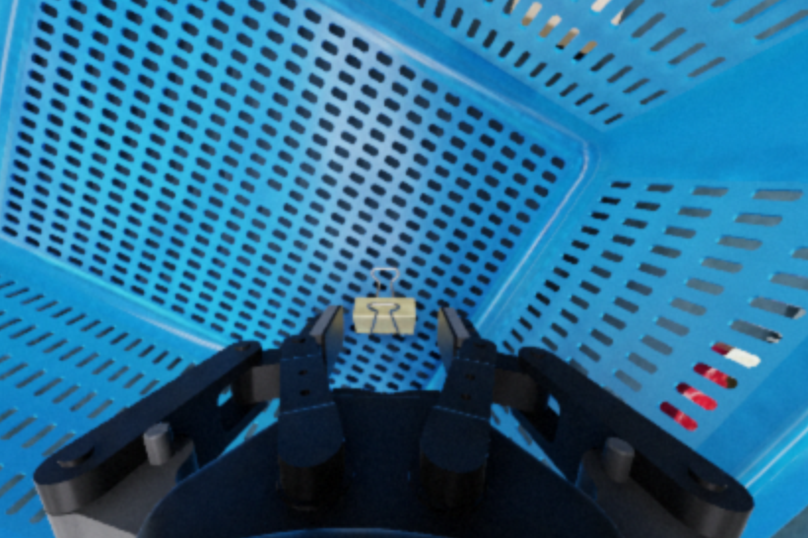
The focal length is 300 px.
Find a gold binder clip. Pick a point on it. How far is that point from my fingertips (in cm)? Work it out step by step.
Where the fingertips would meet: pixel (390, 328), depth ≈ 15.1 cm
Gold binder clip: pixel (401, 312), depth ≈ 15.2 cm
Forward = object depth − fingertip depth = 15.2 − 15.1 = 0.1 cm
Right of the fingertips ≈ 0.6 cm
Down from the fingertips ≈ -0.7 cm
Distance = √(forward² + right² + down²) = √(0.1² + 0.6² + (-0.7)²) = 0.9 cm
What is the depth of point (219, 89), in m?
0.140
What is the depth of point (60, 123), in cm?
14.9
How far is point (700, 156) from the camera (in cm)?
10.5
